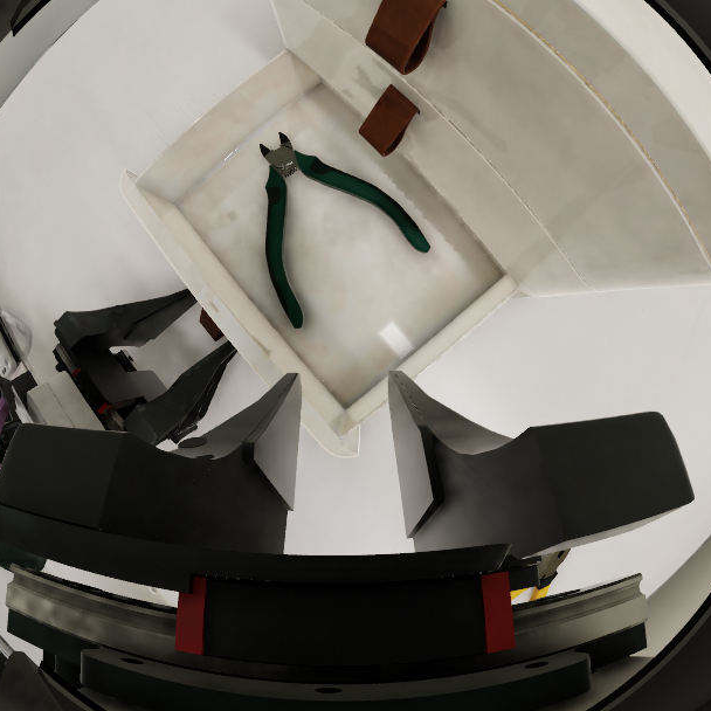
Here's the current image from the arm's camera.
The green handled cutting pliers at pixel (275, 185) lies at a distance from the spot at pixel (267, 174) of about 0.025 m.
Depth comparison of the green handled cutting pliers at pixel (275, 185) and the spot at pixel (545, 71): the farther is the green handled cutting pliers at pixel (275, 185).
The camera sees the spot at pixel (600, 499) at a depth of 0.032 m.
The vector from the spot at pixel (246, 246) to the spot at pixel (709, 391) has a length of 0.517 m.
